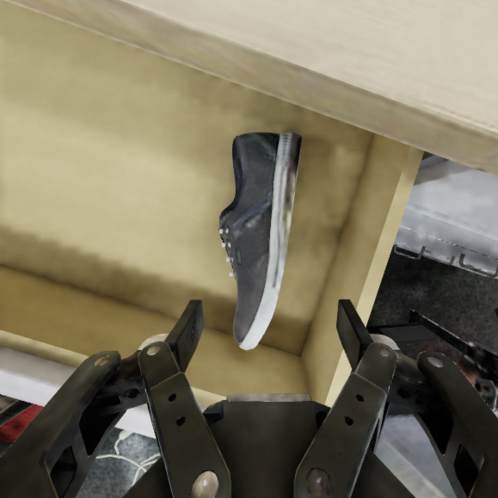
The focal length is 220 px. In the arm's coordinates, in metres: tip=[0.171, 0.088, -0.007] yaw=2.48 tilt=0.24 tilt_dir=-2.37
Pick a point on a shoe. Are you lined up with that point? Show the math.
Shoe: pixel (259, 157)
Spot straight below the gripper: (270, 284)
Error right in the picture ≈ -0.010 m
Error up in the picture ≈ 0.123 m
Picture right, in the arm's axes = (cos(yaw), sin(yaw)) = (cos(2.48), sin(2.48)) = (-0.789, 0.614)
Picture up, in the arm's axes = (-sin(yaw), cos(yaw)) = (-0.614, -0.789)
Move = error right × picture right + error up × picture up = -0.010 × (-0.789, 0.614) + 0.123 × (-0.614, -0.789) = (-0.068, -0.103) m
Goal = tip + move = (0.171, 0.088) + (-0.068, -0.103) = (0.103, -0.015) m
Distance to move = √((-0.068)² + (-0.103)²) = 0.123 m
Lined up (within 0.02 m)? 0.123 ≥ 0.02, so no
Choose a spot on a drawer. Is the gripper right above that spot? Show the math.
Drawer: pixel (424, 223)
Spot straight below the gripper: (270, 284)
Error right in the picture ≈ 0.264 m
Error up in the picture ≈ 0.056 m
Picture right, in the arm's axes = (cos(yaw), sin(yaw)) = (cos(2.48), sin(2.48)) = (-0.789, 0.614)
Picture up, in the arm's axes = (-sin(yaw), cos(yaw)) = (-0.614, -0.789)
Move = error right × picture right + error up × picture up = 0.264 × (-0.789, 0.614) + 0.056 × (-0.614, -0.789) = (-0.243, 0.118) m
Goal = tip + move = (0.171, 0.088) + (-0.243, 0.118) = (-0.072, 0.206) m
Distance to move = √((-0.243)² + 0.118²) = 0.270 m
Lined up (within 0.02 m)? 0.270 ≥ 0.02, so no
